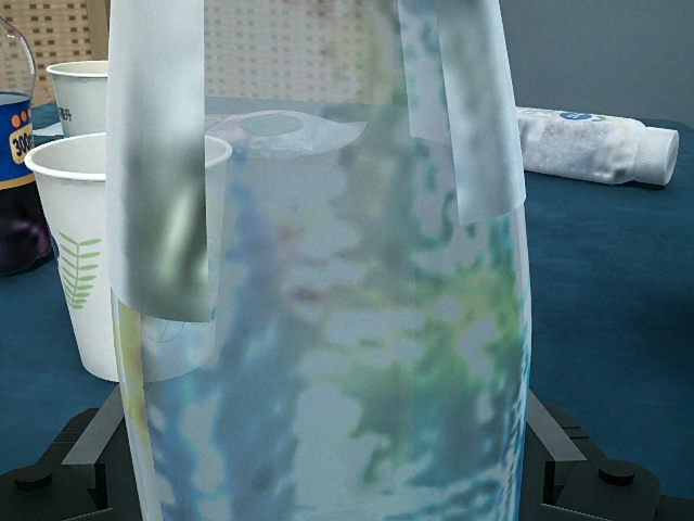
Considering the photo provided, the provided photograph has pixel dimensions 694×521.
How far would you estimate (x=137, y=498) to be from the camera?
0.437ft

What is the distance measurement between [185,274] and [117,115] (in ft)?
0.073

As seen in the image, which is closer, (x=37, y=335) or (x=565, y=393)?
(x=565, y=393)

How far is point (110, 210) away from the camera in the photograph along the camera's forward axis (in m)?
0.101

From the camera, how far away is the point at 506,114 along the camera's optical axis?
10.2cm

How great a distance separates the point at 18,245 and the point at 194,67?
319mm

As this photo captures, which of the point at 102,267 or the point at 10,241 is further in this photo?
the point at 10,241

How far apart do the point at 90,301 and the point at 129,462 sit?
0.153m

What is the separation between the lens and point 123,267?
3.87 inches

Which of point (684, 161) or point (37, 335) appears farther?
point (684, 161)

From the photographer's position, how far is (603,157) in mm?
555

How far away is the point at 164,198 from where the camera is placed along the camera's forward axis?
91mm

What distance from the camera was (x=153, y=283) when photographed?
94 millimetres

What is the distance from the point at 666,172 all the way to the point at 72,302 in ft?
1.422

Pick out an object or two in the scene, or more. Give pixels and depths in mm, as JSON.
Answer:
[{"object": "white tube", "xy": [552, 137], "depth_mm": 572}]

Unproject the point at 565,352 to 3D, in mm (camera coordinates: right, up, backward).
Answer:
(91, -38, -315)

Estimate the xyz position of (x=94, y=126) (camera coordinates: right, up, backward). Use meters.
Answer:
(-0.163, 0.087, -0.486)

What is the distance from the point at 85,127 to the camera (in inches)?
19.16
